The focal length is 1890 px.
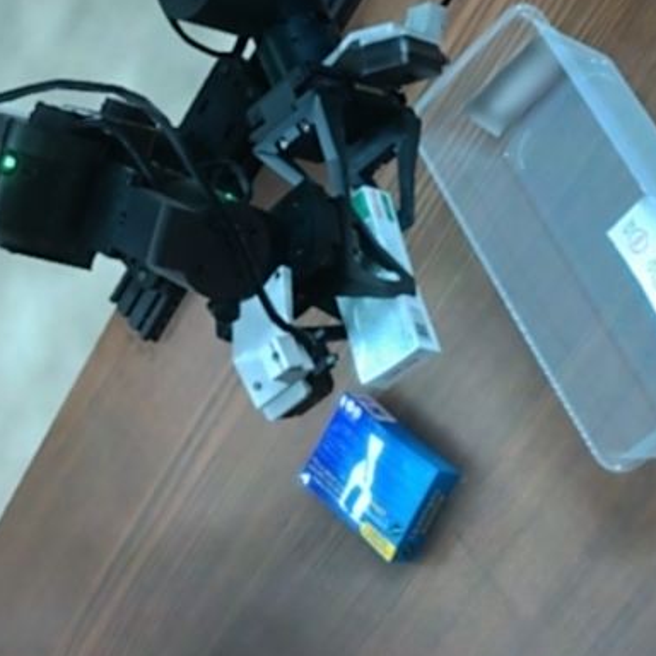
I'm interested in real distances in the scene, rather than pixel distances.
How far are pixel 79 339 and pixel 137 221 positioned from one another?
183.5cm

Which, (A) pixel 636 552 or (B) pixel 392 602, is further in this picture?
(B) pixel 392 602

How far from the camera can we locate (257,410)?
61.14 inches

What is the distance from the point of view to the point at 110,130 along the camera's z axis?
1.047 meters

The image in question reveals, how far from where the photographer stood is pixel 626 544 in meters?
1.304

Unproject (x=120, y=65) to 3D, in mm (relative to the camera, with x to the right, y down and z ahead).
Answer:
(-316, -399, 2859)

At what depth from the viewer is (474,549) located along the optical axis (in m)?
1.390

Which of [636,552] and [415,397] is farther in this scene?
[415,397]

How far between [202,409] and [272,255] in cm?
48.5

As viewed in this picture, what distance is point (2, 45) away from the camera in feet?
10.046

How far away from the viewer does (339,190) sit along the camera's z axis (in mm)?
1220

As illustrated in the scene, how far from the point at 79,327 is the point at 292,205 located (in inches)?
68.55

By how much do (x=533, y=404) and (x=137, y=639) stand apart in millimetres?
449

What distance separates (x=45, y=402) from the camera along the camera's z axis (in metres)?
2.883

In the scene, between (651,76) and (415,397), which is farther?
(415,397)

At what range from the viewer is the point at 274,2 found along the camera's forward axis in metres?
1.289

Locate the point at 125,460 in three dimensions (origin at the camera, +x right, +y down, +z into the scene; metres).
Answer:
(-0.177, 0.115, 1.652)

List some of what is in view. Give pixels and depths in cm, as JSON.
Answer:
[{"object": "blue box", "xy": [398, 506], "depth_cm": 140.3}, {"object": "clear plastic container", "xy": [549, 140], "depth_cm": 138.4}]
